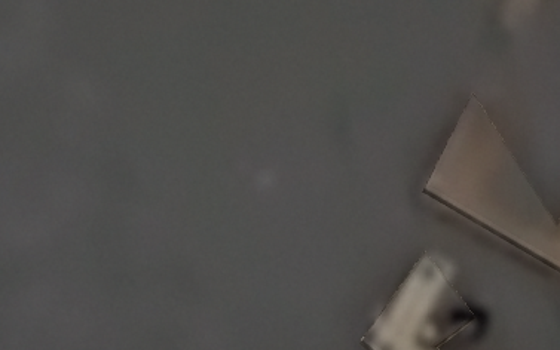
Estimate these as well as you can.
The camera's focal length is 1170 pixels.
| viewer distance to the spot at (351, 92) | 163 millimeters. |
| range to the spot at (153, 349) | 148 millimeters. |
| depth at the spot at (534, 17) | 168 millimeters. |
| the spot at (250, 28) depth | 166 millimeters. |
